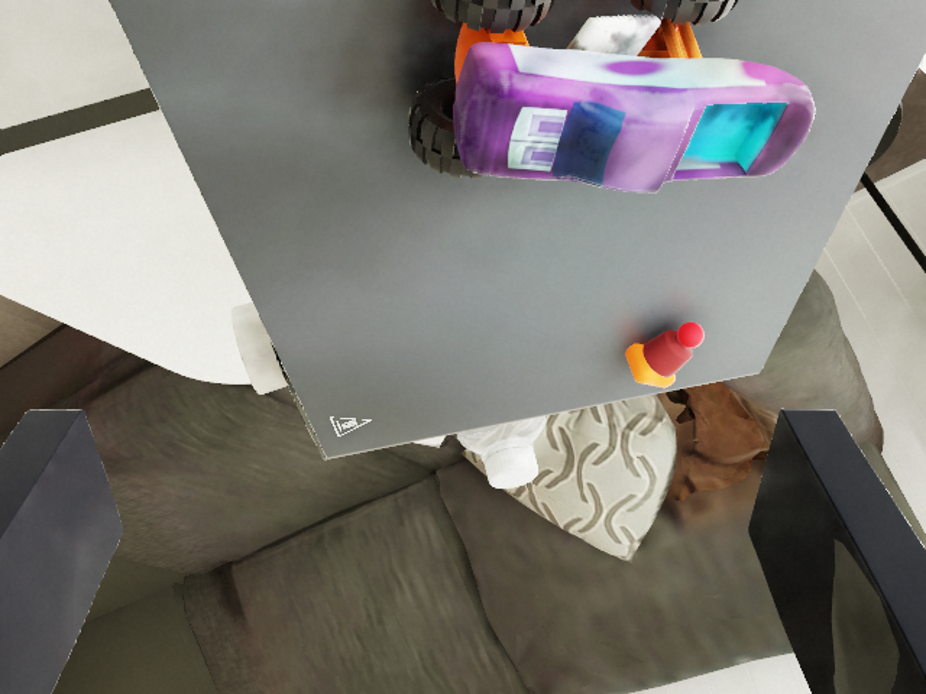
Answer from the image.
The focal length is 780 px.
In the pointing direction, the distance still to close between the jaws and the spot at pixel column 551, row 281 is 14.5 cm.
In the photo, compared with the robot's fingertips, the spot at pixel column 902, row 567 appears lower.
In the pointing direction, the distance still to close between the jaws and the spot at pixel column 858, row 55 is 12.7 cm.
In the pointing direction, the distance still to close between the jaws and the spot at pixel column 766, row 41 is 11.8 cm.
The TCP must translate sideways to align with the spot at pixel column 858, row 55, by 10.9 cm right.
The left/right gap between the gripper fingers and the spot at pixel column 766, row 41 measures 8.0 cm right.
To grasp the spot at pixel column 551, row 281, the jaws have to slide right.
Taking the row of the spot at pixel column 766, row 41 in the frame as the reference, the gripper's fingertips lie below it.
